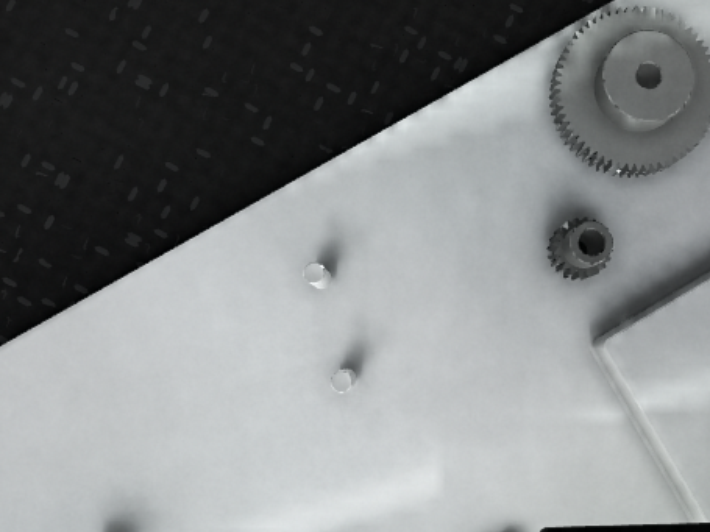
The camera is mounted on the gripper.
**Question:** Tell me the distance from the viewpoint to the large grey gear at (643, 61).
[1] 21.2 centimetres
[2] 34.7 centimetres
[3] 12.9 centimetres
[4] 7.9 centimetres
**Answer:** [1]

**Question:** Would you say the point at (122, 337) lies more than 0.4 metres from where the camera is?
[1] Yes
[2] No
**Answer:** [2]

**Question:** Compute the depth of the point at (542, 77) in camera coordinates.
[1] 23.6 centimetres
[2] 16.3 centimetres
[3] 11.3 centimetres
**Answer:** [1]

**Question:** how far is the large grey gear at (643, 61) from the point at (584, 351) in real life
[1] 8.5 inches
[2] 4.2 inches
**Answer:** [2]

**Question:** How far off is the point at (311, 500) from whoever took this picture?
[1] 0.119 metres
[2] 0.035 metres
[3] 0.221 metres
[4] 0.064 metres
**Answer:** [3]

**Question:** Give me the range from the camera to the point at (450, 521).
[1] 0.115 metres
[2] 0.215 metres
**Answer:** [2]

